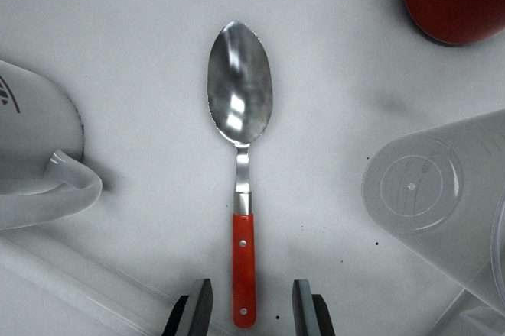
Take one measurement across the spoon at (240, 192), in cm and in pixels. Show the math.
Real size ~ 19.0 cm
Opposite edges: (240, 21), (240, 328)
Size in the image = 328 - 21 = 307 px
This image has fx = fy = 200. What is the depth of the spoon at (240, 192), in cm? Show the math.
Depth = focal length * real size / size in the image = 200 * 19.0 / 307 = 12.4 cm
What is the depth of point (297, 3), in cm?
12.3
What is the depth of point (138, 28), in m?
0.125
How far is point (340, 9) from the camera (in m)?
0.123
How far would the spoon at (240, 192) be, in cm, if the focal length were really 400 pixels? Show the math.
Depth = focal length * real size / size in the image = 400 * 19.0 / 307 = 24.8 cm
